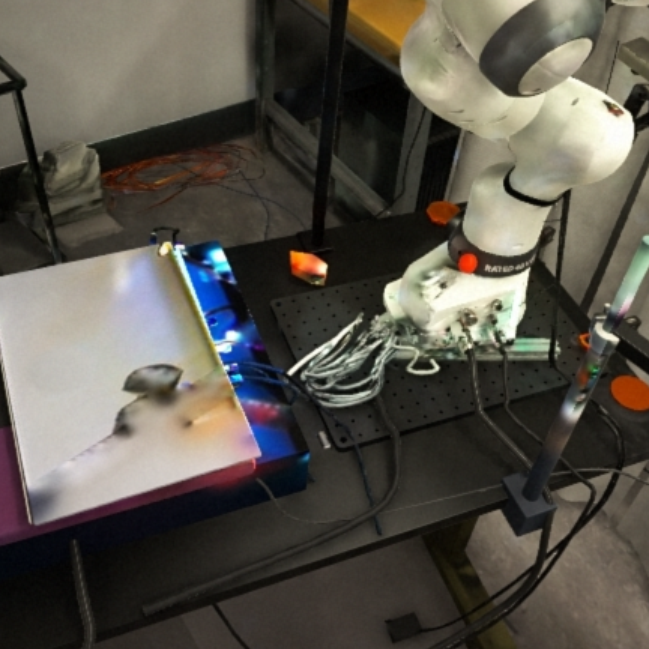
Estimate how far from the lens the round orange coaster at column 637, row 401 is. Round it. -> Roughly 117 cm.
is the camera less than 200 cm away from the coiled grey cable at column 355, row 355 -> yep
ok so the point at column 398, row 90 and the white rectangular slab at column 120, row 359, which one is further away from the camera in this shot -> It's the point at column 398, row 90.
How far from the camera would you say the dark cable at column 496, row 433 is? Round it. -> 106 cm or so.
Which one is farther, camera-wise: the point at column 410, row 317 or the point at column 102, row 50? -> That would be the point at column 102, row 50.
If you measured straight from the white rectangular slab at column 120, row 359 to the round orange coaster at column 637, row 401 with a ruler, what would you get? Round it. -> Somewhere around 76 cm.
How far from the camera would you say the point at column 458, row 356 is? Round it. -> Approximately 119 cm.
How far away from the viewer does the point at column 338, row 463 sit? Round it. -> 106 cm, roughly.
